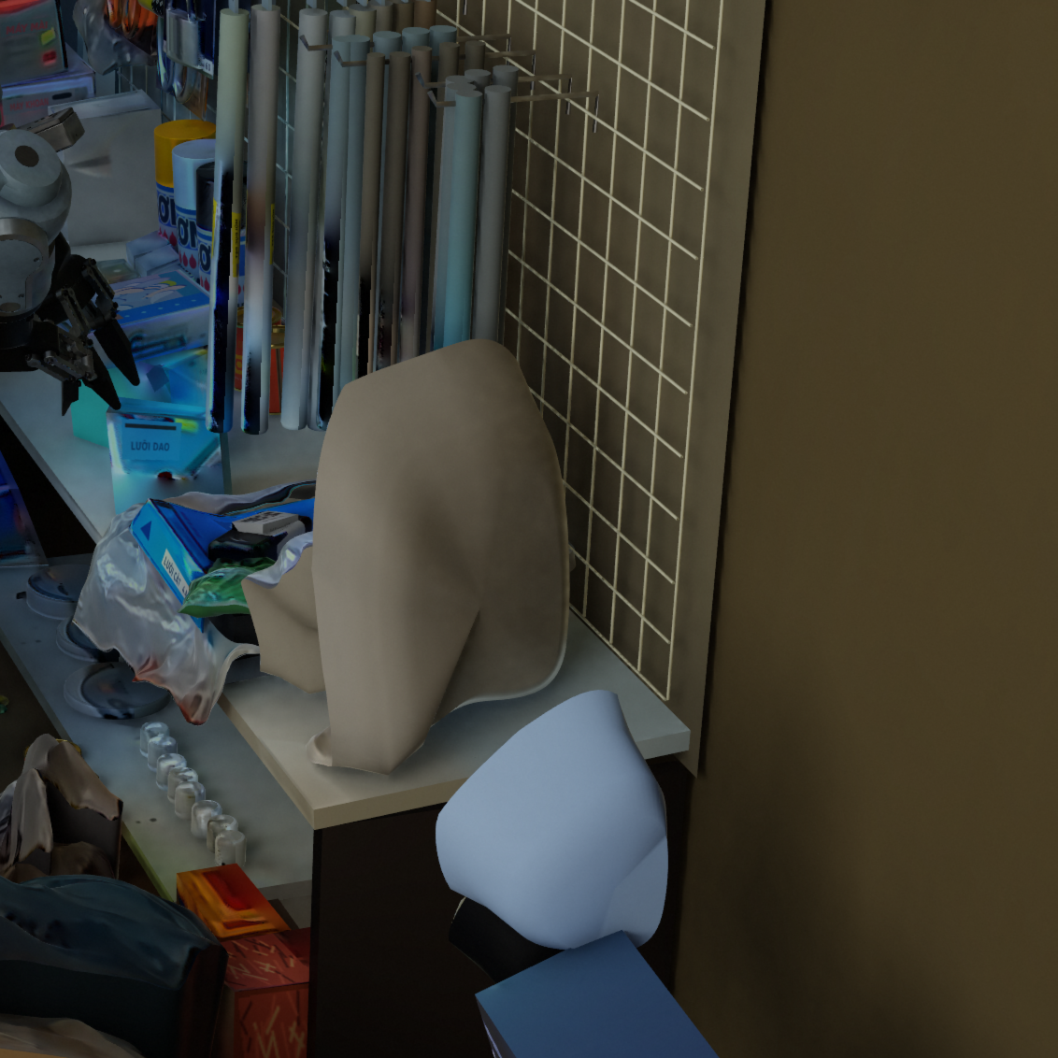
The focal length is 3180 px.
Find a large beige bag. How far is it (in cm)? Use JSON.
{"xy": [396, 551], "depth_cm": 229.2}
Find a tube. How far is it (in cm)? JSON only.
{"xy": [296, 384], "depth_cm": 271.5}
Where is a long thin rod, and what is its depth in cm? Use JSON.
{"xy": [415, 235], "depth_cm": 253.6}
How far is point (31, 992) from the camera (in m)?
2.25
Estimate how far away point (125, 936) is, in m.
2.34
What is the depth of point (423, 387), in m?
2.33
